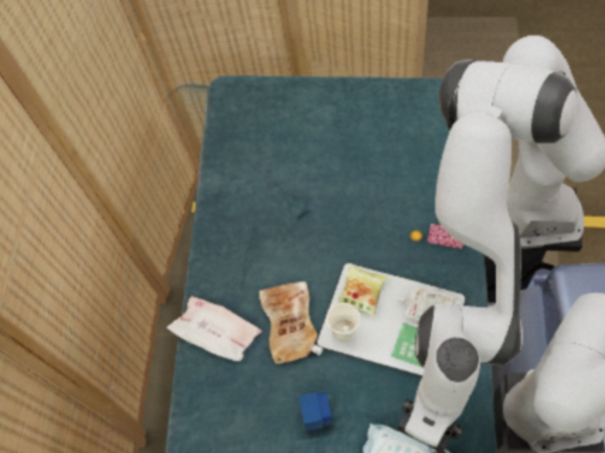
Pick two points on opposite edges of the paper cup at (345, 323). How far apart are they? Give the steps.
True size: about 8.2 cm
Edges: (336, 304), (352, 337)
Apparent size = sqrt((352 - 336)^2 + (337 - 304)^2) = 37 px
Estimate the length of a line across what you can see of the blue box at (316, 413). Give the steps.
True size: about 7.8 cm
Edges: (312, 393), (319, 428)
Apparent size = sqrt((319 - 312)^2 + (428 - 393)^2) = 36 px
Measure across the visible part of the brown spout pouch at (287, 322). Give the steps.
True size: about 8.8 cm
Edges: (270, 326), (308, 318)
Apparent size = sqrt((308 - 270)^2 + (326 - 318)^2) = 39 px
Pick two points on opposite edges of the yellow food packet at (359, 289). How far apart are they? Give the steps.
True size: about 8.6 cm
Edges: (344, 284), (379, 296)
Apparent size = sqrt((379 - 344)^2 + (296 - 284)^2) = 37 px
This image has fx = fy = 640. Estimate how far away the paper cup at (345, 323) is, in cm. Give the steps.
Depth = focal length * true size / apparent size = 640 * 8.2 / 37 = 141.8 cm
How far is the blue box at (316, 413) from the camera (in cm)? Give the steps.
Depth = focal length * true size / apparent size = 640 * 7.8 / 36 = 138.7 cm
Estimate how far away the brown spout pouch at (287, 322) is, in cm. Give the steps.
Depth = focal length * true size / apparent size = 640 * 8.8 / 39 = 144.4 cm
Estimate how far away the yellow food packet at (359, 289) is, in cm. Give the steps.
Depth = focal length * true size / apparent size = 640 * 8.6 / 37 = 148.8 cm
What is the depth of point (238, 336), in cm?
144.7
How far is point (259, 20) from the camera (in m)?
2.131
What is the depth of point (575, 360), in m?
1.043
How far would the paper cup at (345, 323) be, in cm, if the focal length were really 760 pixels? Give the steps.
Depth = focal length * true size / apparent size = 760 * 8.2 / 37 = 168.4 cm
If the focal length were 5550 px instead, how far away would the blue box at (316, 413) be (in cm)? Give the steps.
Depth = focal length * true size / apparent size = 5550 * 7.8 / 36 = 1202.5 cm
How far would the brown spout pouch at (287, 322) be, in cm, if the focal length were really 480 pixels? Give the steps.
Depth = focal length * true size / apparent size = 480 * 8.8 / 39 = 108.3 cm
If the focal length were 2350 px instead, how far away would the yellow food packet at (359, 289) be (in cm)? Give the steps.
Depth = focal length * true size / apparent size = 2350 * 8.6 / 37 = 546.2 cm
